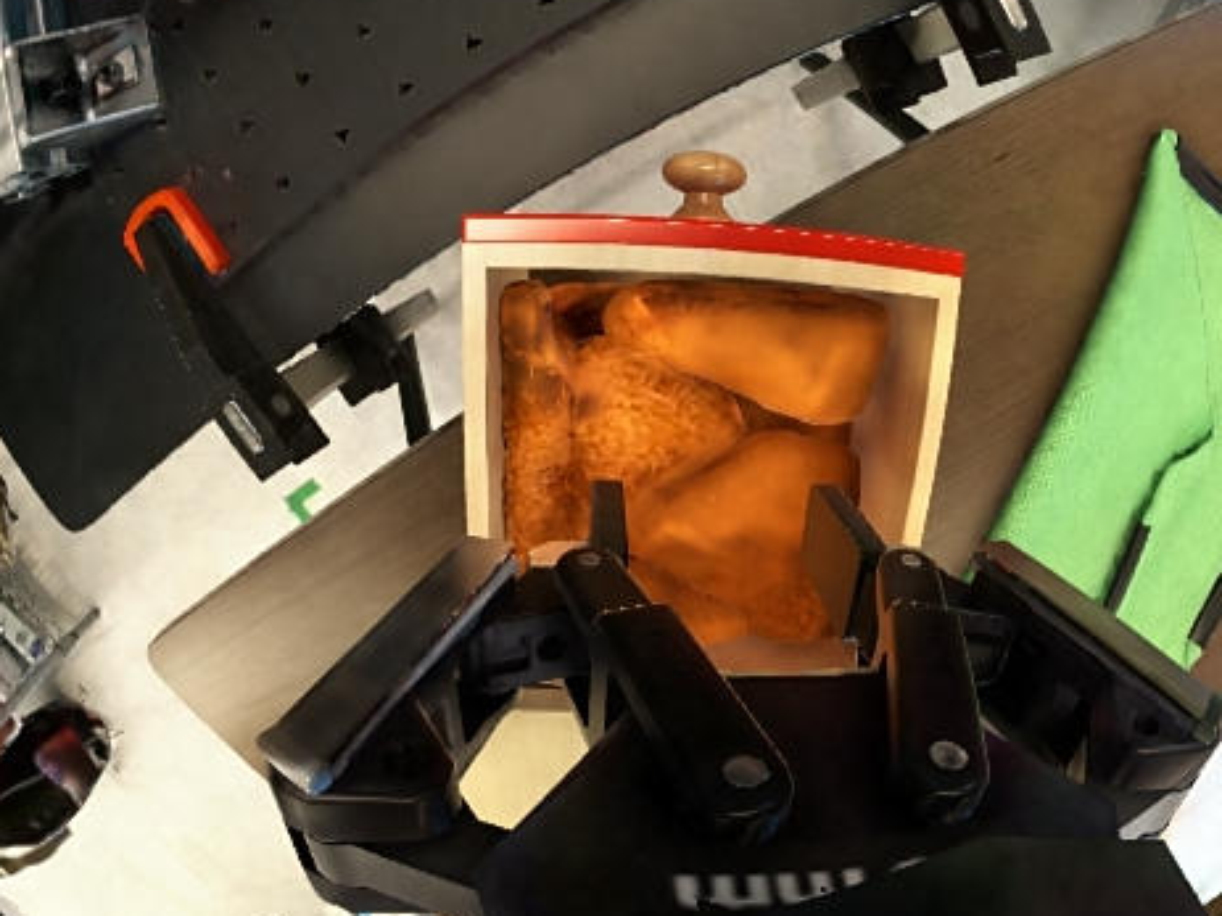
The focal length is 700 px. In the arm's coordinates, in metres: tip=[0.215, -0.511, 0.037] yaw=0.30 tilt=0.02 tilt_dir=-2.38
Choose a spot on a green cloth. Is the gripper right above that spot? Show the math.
Green cloth: at (1120, 434)
Spot straight below the gripper: (707, 491)
Error right in the picture ≈ 0.193 m
Error up in the picture ≈ 0.003 m
Picture right, in the arm's axes = (cos(yaw), sin(yaw)) = (cos(0.30), sin(0.30)) = (0.955, 0.296)
Picture up, in the arm's axes = (-sin(yaw), cos(yaw)) = (-0.296, 0.955)
Move = error right * picture right + error up * picture up = 0.193 * (0.955, 0.296) + 0.003 * (-0.296, 0.955) = (0.183, 0.060) m
New position = tip + move = (0.215, -0.511) + (0.183, 0.060) = (0.398, -0.451) m
Length of the move = sqrt(0.183^2 + 0.060^2) = 0.193 m
Lined up (within 0.02 m)? 0.193 >= 0.02, so no
